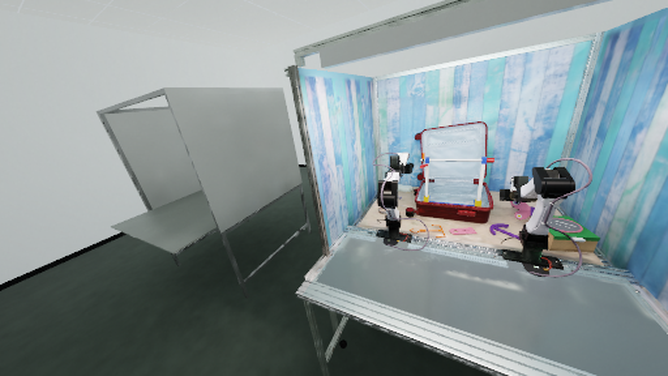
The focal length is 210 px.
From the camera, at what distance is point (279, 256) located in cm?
240.0

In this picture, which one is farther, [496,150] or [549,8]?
[496,150]

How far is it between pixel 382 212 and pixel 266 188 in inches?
45.05

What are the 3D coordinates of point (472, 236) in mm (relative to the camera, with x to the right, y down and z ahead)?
(760, 268, 1136)

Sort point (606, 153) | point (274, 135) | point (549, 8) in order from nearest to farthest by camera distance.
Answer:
1. point (549, 8)
2. point (606, 153)
3. point (274, 135)

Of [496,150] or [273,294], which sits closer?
[496,150]

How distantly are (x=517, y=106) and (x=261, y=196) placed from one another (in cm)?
207.5

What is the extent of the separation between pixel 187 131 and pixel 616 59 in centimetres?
234.8

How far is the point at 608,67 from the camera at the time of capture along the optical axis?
1027mm

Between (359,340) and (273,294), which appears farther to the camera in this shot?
(273,294)

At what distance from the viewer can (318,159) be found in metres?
1.056

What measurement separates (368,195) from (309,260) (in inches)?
41.58

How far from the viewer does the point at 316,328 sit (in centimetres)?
108.4

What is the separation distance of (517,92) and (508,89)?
0.054 meters

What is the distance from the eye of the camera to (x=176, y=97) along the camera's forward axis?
1311 millimetres

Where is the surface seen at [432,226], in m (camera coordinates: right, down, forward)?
(0.604, 0.236, 1.273)

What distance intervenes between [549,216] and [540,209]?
41 mm

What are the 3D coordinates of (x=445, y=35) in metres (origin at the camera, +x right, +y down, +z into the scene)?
(0.318, -0.434, 0.593)

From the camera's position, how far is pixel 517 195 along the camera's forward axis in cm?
100.6

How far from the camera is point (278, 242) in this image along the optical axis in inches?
105.20

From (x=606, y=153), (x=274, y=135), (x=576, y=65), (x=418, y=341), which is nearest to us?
(x=418, y=341)

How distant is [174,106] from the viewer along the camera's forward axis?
130.2cm

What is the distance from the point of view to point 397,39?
2.119ft
